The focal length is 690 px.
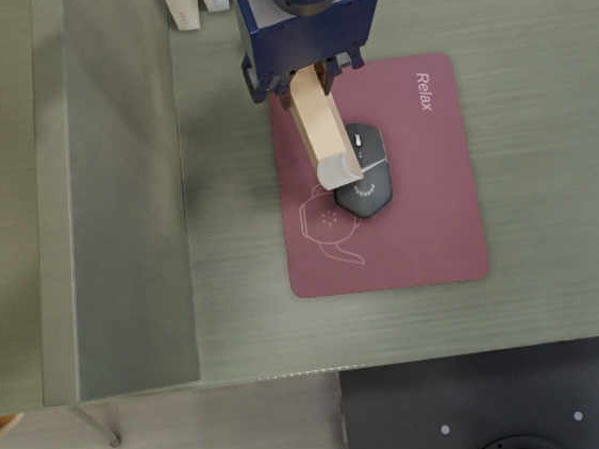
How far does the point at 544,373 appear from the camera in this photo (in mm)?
1064

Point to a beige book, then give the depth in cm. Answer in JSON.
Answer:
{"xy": [330, 172], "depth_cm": 61.4}

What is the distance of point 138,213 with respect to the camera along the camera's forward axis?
514mm

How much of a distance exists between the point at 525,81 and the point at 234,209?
35.6cm

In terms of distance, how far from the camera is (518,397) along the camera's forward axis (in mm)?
1057

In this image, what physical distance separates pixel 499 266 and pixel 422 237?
0.085m

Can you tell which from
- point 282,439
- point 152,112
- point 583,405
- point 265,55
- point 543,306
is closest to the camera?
point 265,55

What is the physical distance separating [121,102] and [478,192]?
41.9 centimetres

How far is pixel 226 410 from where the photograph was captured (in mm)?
1414

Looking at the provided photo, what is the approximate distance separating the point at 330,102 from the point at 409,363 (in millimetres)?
518

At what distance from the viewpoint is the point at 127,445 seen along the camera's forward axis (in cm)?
139.9

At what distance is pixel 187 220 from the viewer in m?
0.749

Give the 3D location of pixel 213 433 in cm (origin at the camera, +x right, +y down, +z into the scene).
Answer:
(-17.6, 42.3, 140.5)

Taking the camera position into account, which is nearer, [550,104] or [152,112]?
[152,112]

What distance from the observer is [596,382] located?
1062 millimetres

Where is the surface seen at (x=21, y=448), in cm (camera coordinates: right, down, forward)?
(-56.8, 45.8, 139.5)

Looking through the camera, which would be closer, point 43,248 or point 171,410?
point 43,248

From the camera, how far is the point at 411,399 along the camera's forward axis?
3.462 feet
